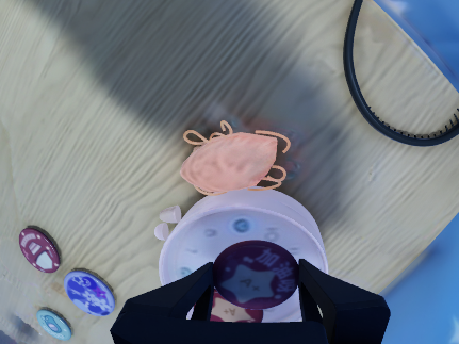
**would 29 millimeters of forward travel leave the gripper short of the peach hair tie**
yes

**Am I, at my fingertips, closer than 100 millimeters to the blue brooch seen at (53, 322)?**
no

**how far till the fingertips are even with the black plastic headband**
55 millimeters

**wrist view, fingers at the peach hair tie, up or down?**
up

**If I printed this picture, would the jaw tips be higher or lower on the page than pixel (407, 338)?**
higher

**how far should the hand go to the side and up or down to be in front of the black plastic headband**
right: 80 millimeters, up: 77 millimeters

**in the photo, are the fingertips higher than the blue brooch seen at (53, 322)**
yes

